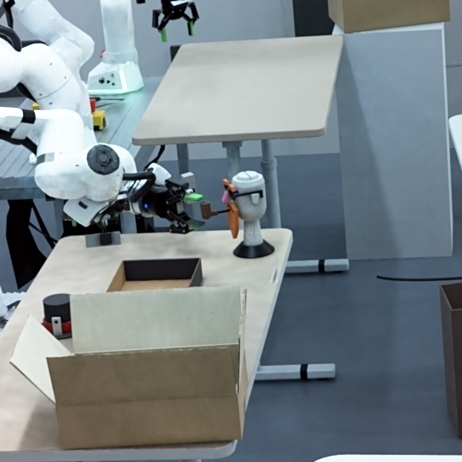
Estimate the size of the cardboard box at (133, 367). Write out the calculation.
Physical size ≈ 43.2 cm
Edge pixels: (21, 374), (245, 361)
Apparent size = √((245 - 21)² + (374 - 361)²) = 224 px
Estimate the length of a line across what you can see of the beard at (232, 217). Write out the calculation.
Physical size ≈ 9.2 cm
Edge pixels: (231, 202), (235, 238)
Apparent size = √((235 - 231)² + (238 - 202)²) = 36 px
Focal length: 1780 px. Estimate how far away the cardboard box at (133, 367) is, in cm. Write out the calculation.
Distance from the camera = focal length · physical size / apparent size = 1780 · 43.2 / 224 = 343.3 cm
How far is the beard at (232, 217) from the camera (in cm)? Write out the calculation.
Distance from the camera = focal length · physical size / apparent size = 1780 · 9.2 / 36 = 454.9 cm
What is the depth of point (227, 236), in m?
4.495
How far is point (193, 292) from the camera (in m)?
3.597
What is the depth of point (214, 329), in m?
3.596
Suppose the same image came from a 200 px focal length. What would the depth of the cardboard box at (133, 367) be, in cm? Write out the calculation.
Distance from the camera = focal length · physical size / apparent size = 200 · 43.2 / 224 = 38.6 cm
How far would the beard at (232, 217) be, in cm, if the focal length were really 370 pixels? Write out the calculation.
Distance from the camera = focal length · physical size / apparent size = 370 · 9.2 / 36 = 94.6 cm
